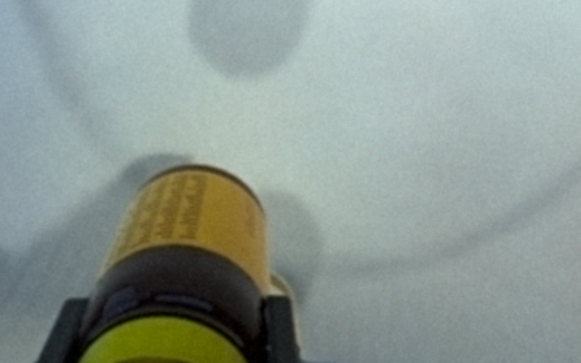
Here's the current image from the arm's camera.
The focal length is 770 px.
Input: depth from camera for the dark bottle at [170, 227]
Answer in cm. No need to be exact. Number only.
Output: 19
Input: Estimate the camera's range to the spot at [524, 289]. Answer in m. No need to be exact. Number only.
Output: 0.38
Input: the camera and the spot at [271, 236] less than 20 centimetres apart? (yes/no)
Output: no
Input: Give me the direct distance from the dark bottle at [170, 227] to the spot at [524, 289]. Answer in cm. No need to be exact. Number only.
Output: 24
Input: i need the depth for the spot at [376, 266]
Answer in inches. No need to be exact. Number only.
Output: 15
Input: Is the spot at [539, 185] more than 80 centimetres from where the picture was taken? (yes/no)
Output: no
